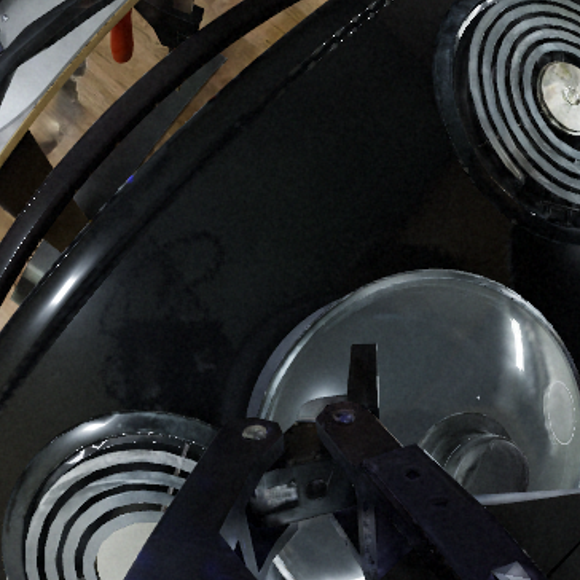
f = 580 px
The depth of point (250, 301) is 0.34 m.
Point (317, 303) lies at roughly 0.35 m from the camera.
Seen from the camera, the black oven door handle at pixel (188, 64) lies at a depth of 0.40 m.
